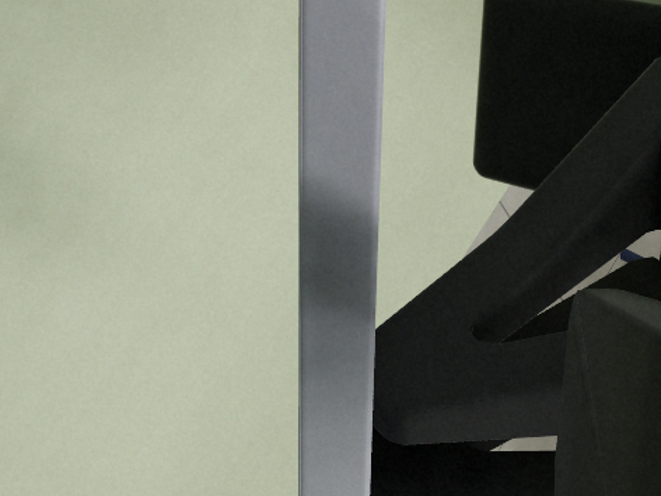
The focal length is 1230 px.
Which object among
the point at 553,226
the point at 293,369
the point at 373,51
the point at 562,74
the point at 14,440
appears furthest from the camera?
the point at 293,369

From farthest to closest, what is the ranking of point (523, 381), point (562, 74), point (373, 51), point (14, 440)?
point (14, 440) > point (562, 74) > point (523, 381) > point (373, 51)

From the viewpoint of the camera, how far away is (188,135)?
393 millimetres

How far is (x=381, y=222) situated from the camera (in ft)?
1.57

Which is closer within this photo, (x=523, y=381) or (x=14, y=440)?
(x=523, y=381)

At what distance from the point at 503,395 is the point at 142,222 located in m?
0.27

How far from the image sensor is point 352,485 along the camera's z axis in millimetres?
87

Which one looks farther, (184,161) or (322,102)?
(184,161)

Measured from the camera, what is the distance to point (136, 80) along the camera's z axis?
37.1 centimetres

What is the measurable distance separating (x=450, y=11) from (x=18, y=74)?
0.19m

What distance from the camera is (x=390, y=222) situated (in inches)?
19.04

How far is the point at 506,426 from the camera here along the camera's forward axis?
0.13 m

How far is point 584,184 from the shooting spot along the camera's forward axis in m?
0.16

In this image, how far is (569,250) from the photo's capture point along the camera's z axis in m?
0.15

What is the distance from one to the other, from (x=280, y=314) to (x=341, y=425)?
14.56 inches

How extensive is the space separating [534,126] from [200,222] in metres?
0.18

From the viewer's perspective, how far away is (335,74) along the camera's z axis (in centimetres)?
7.4

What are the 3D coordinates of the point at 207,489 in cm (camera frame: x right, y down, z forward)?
(-4.5, 8.9, 45.5)

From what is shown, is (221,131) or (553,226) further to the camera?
(221,131)

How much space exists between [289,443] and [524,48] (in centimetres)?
27.3

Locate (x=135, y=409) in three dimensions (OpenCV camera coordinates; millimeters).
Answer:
(-66, 54, 414)

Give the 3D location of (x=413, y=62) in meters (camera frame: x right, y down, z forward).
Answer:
(0.031, -0.069, 0.463)

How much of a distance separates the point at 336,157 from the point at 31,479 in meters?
0.34
